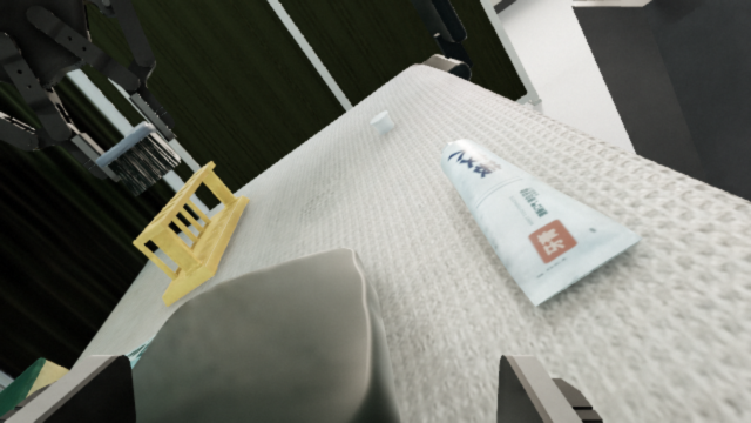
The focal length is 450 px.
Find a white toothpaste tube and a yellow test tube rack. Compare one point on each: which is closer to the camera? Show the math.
White toothpaste tube: pixel (561, 234), depth: about 21.4 cm
Yellow test tube rack: pixel (217, 229), depth: about 63.0 cm
Compare the depths: 21.4 < 63.0
Answer: white toothpaste tube
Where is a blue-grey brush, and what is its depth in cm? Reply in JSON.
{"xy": [146, 152], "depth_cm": 27.4}
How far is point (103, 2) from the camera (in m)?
0.289
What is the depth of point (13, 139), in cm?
28.2
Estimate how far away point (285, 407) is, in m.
0.099
